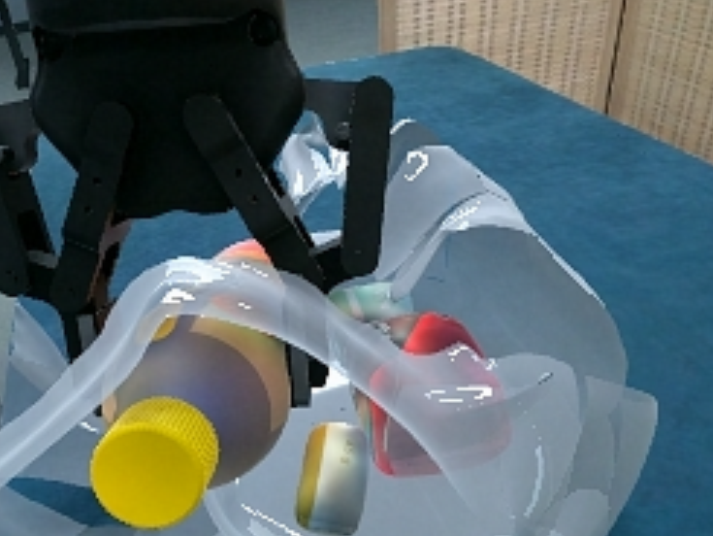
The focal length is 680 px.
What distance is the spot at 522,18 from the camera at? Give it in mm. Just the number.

1299

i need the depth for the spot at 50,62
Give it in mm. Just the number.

203

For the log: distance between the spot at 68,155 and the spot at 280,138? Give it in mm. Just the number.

65

